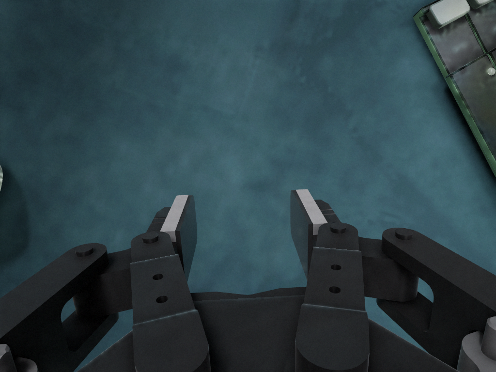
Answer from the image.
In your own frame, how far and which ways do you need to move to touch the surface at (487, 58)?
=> Roughly 168 millimeters right, 63 millimeters up and 116 millimeters forward.
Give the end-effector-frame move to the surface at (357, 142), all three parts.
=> 84 millimeters right, 6 millimeters up and 115 millimeters forward to get there.
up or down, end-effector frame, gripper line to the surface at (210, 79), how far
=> Moving 48 millimeters up aligns it.
